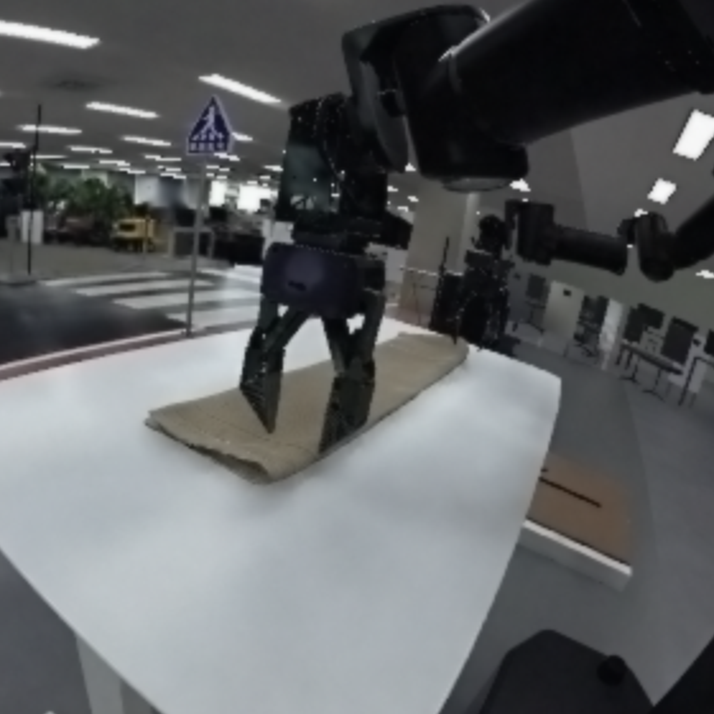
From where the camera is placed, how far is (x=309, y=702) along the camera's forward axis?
199 mm

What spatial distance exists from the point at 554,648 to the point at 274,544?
0.86 m

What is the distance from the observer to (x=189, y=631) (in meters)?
0.22

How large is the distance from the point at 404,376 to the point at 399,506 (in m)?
0.39

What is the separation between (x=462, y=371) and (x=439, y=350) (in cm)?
10.0

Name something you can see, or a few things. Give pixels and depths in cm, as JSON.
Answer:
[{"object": "white box", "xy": [620, 577], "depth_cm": 159.8}, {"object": "brown board", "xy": [600, 529], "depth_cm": 185.2}]

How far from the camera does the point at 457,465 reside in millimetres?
524

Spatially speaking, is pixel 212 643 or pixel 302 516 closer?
pixel 212 643

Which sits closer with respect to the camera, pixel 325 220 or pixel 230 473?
pixel 325 220

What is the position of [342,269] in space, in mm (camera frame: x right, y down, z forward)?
(-8, -62, 337)

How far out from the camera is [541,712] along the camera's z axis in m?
0.67

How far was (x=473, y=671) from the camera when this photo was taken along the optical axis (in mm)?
1115

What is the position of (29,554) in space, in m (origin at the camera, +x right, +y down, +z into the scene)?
(-0.209, 0.122, 0.238)

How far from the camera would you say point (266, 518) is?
0.35 metres

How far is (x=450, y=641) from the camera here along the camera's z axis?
26.4cm

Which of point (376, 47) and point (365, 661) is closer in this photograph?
point (365, 661)

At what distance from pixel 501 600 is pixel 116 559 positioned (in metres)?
1.51

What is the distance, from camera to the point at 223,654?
21.5 cm
